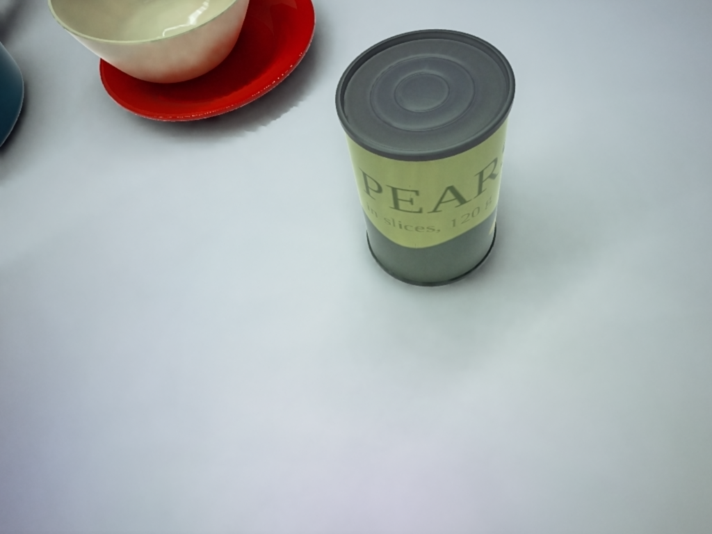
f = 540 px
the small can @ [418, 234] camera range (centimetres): 14.9
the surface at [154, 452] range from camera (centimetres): 15.9
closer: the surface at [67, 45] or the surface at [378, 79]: surface at [378, 79]
